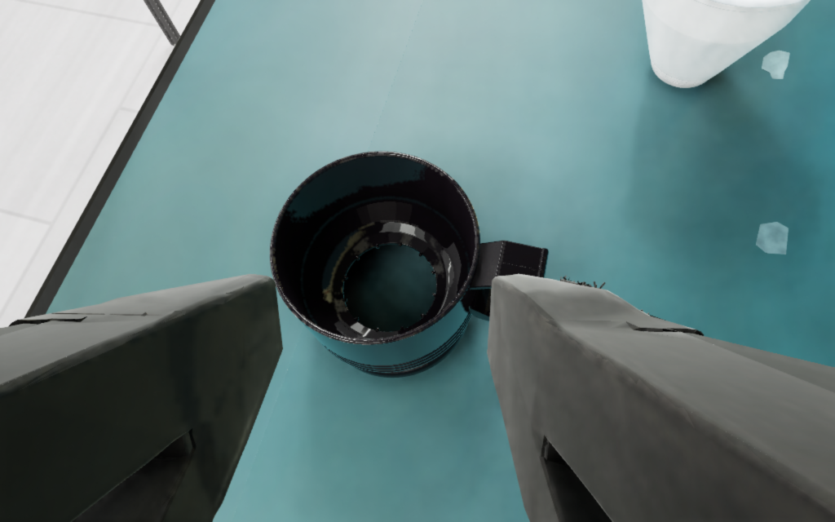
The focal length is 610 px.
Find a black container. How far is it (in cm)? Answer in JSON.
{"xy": [440, 218], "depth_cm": 25.1}
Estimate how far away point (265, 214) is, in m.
0.296
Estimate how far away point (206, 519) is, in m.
0.062
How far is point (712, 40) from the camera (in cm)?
25.1
